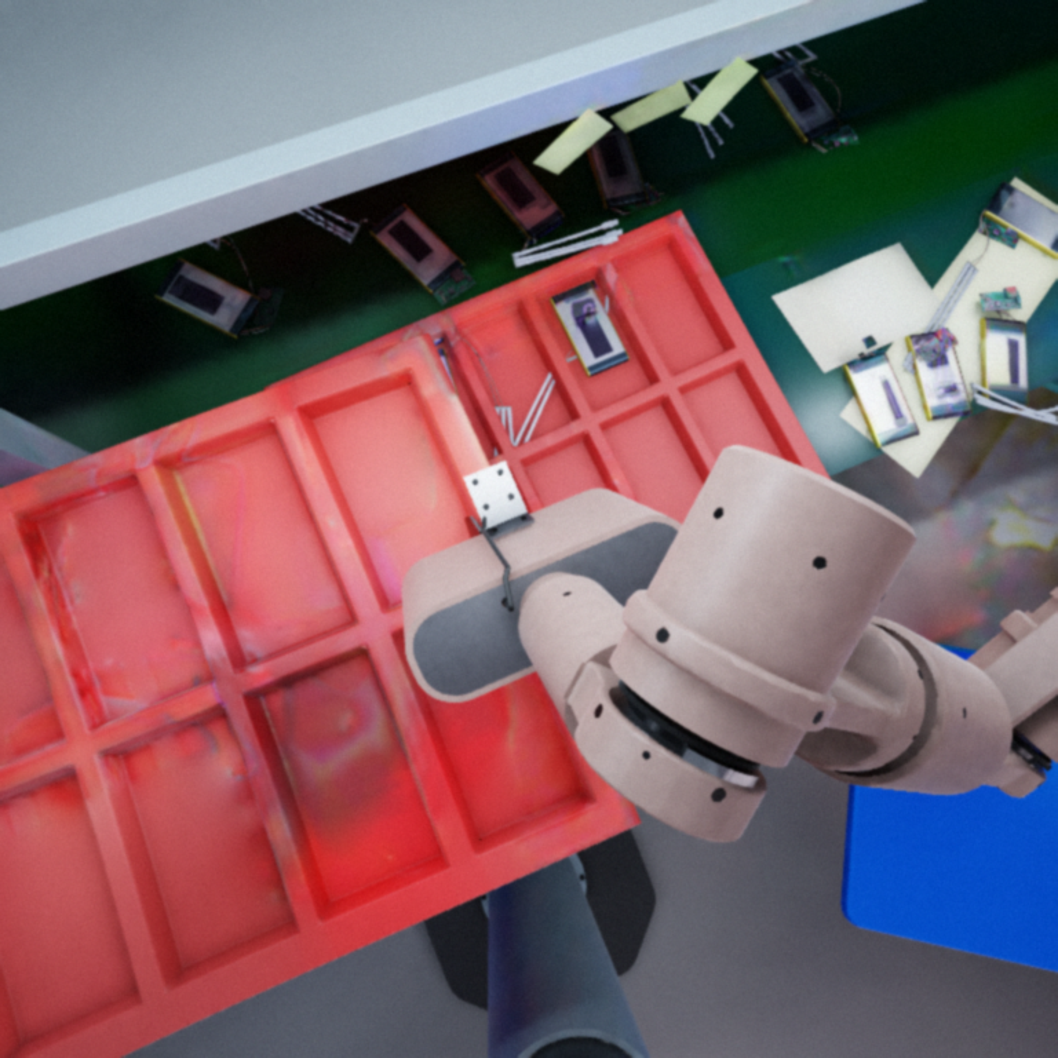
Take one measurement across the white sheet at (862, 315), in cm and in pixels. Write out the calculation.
True size: about 11.6 cm
Opposite edges: (841, 267), (878, 348)
Apparent size = sqrt((878 - 841)^2 + (348 - 267)^2) = 89 px
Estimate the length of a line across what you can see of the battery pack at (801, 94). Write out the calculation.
True size: about 13.9 cm
Opposite edges: (782, 56), (826, 144)
Apparent size = sqrt((826 - 782)^2 + (144 - 56)^2) = 98 px
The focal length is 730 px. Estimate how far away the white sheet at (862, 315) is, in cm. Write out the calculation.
Distance from the camera = focal length * true size / apparent size = 730 * 11.6 / 89 = 95.1 cm
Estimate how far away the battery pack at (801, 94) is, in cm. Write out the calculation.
Distance from the camera = focal length * true size / apparent size = 730 * 13.9 / 98 = 103.5 cm
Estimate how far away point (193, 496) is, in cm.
54.6
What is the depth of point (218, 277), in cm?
88.2
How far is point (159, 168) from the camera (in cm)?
44.8
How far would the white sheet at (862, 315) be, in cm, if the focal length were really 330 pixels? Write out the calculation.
Distance from the camera = focal length * true size / apparent size = 330 * 11.6 / 89 = 43.0 cm
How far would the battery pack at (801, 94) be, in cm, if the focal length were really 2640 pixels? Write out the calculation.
Distance from the camera = focal length * true size / apparent size = 2640 * 13.9 / 98 = 374.4 cm
